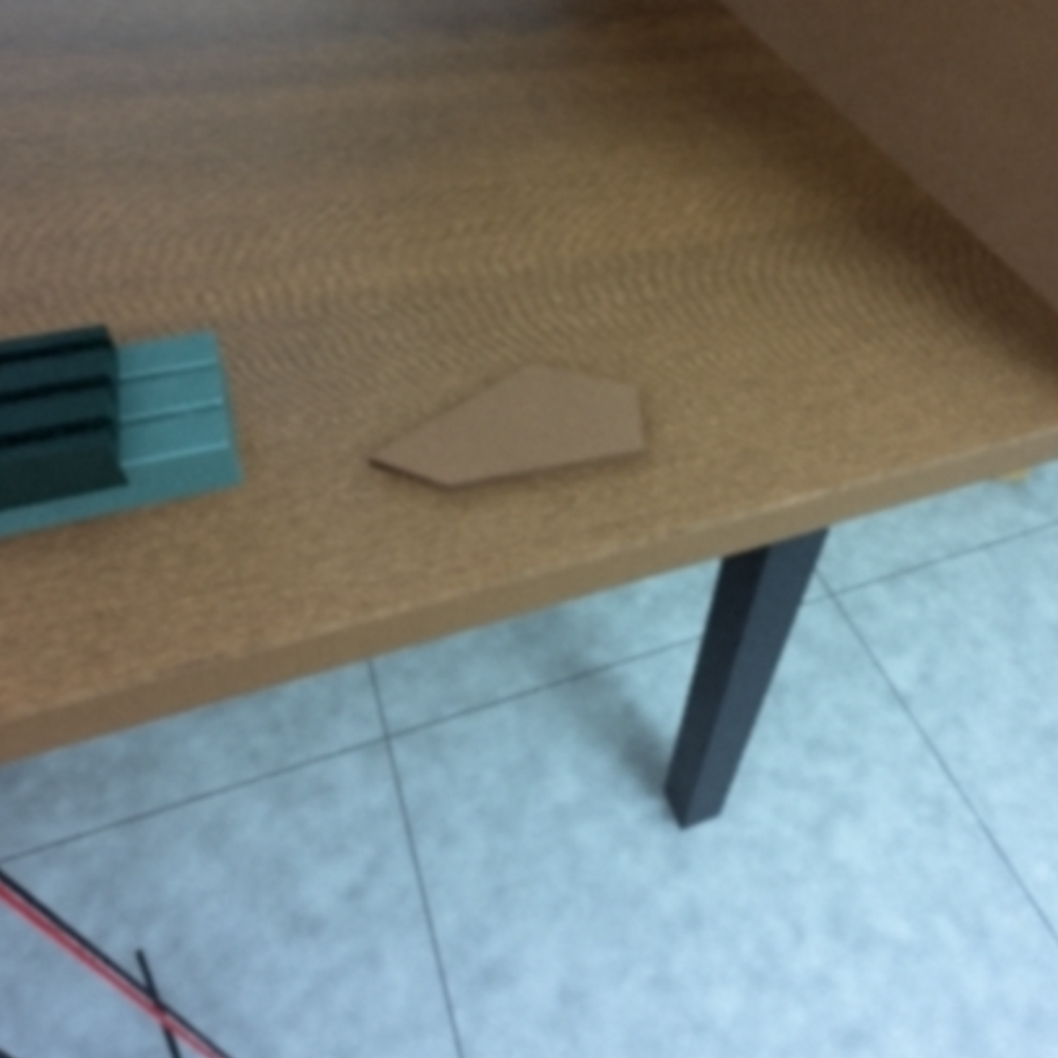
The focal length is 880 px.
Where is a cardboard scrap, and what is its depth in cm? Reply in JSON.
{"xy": [516, 425], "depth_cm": 32.7}
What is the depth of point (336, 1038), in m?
0.805
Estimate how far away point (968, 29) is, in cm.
44.1
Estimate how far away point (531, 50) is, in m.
0.575
